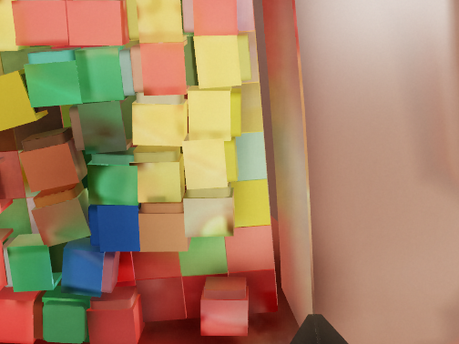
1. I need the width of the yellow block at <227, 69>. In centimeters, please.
1.6 centimeters
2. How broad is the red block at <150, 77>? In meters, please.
0.015 meters
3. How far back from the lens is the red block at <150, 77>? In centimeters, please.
22.0 centimeters
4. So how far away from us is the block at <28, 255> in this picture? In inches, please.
9.2 inches
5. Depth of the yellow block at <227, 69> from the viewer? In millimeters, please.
220 millimeters
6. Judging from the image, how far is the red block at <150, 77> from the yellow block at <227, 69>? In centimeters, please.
2.2 centimeters
